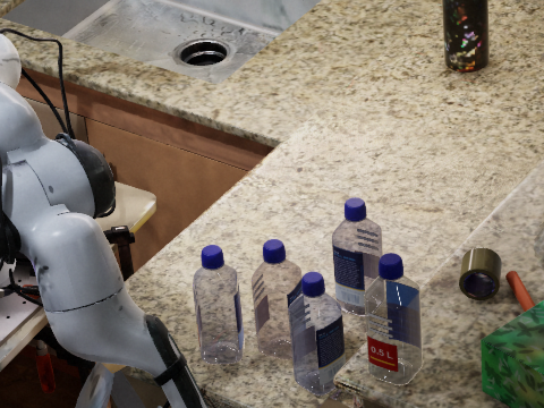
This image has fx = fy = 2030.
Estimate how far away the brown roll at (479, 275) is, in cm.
275.8
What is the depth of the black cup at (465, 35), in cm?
338.3
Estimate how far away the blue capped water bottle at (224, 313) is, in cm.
284.2
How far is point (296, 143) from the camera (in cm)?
327.0
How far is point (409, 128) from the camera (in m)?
3.28
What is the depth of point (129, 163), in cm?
357.6
